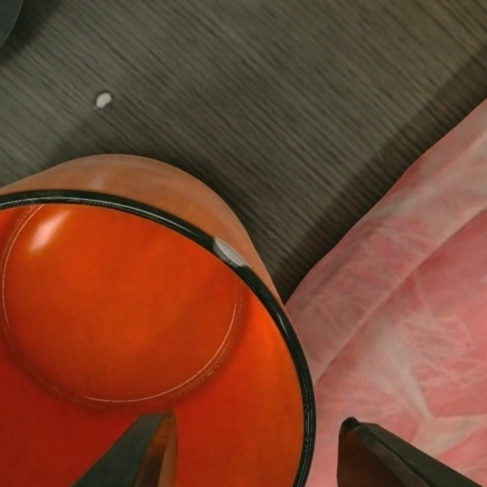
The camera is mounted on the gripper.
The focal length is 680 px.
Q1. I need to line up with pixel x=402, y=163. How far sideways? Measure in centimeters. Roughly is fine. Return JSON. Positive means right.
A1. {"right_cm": 5}

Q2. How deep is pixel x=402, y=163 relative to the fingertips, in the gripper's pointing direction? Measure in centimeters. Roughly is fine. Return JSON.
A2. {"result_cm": 11}

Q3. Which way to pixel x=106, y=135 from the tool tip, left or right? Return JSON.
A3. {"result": "left"}

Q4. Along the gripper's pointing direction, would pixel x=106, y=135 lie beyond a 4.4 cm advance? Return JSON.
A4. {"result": true}

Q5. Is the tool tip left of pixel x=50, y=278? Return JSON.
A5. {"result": false}

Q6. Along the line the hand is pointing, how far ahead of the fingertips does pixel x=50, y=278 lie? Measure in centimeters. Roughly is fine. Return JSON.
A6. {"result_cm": 8}

